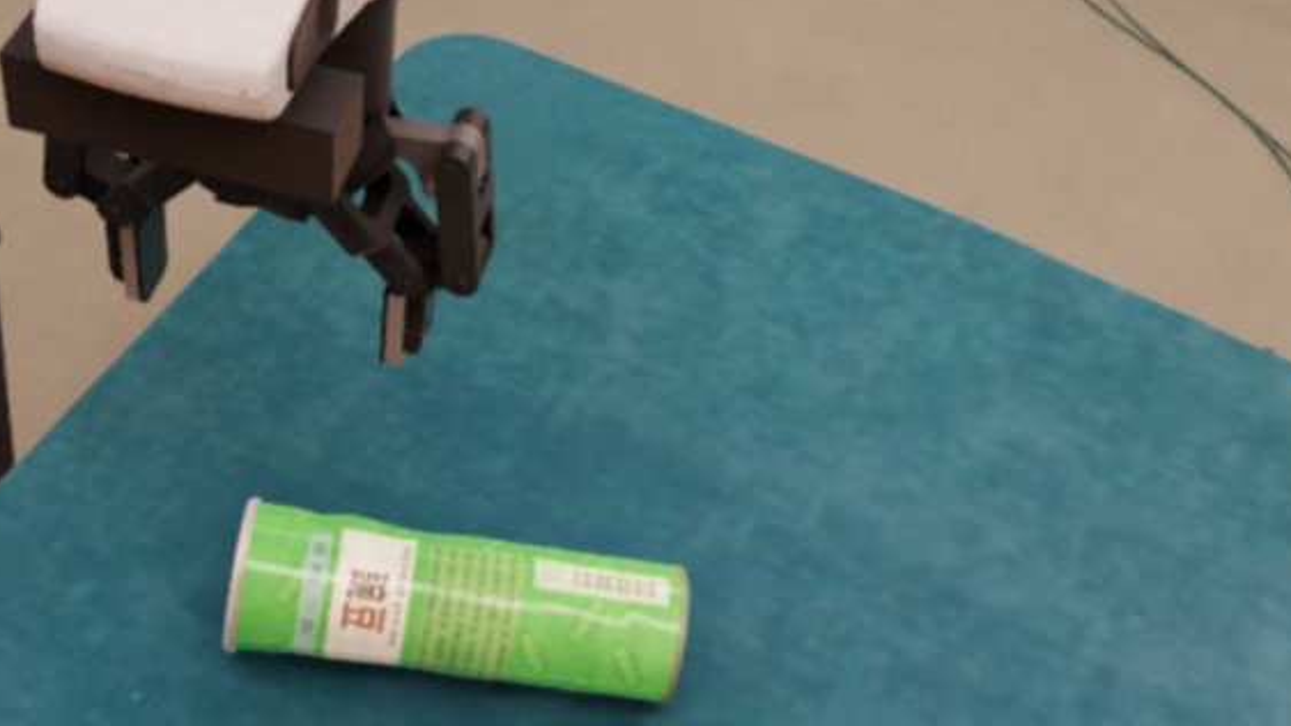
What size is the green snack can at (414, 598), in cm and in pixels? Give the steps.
Physical size: about 20.0 cm
Edges: (243, 574), (684, 637)
Size in pixels = sqrt((684 - 243)^2 + (637 - 574)^2) = 445 px
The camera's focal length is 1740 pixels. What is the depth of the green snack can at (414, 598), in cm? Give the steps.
Distance = focal length * physical size / size in pixels = 1740 * 20.0 / 445 = 78.2 cm
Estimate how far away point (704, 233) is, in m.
1.070
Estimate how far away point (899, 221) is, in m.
1.109
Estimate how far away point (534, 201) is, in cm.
106.4
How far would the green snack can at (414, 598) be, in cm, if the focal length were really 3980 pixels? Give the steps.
Distance = focal length * physical size / size in pixels = 3980 * 20.0 / 445 = 178.9 cm
